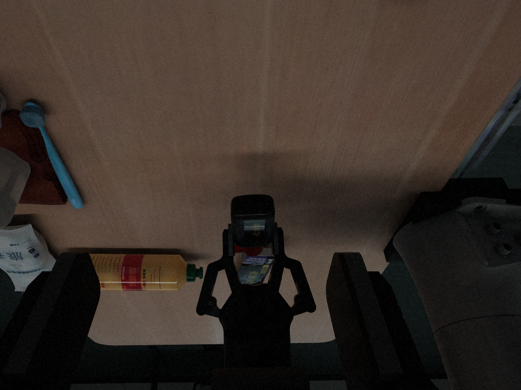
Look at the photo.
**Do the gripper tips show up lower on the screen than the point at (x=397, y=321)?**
No

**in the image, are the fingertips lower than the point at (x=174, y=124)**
Yes

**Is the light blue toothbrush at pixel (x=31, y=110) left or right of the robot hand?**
Left

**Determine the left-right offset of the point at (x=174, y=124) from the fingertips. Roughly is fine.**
0.06 m to the left

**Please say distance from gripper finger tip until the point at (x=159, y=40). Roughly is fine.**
0.26 m

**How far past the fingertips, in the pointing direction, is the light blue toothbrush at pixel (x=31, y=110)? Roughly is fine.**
0.25 m

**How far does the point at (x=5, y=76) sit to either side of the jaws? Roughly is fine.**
0.21 m to the left

